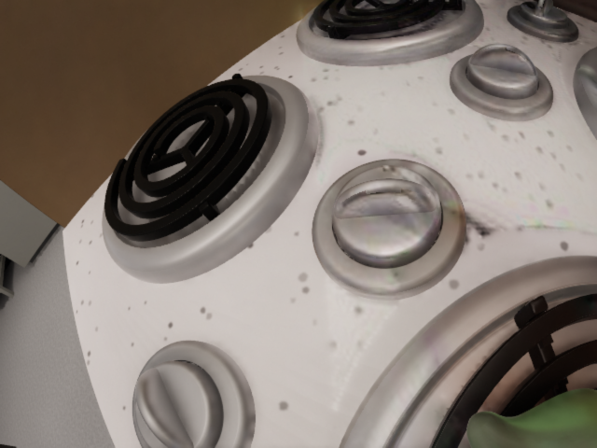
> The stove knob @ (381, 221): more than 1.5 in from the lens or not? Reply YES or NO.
YES
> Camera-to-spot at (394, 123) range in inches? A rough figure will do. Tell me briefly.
It's roughly 5 in from the lens.
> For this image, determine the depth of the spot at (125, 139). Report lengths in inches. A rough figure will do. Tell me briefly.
8 in.
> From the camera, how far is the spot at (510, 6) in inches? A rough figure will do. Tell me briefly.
I'd estimate 6 in.
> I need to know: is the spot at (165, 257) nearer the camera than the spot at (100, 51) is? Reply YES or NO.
YES
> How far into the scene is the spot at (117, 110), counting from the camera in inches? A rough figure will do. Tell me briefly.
That's 7 in.
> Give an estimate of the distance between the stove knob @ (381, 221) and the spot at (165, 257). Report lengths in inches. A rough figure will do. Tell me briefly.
Looks like 3 in.
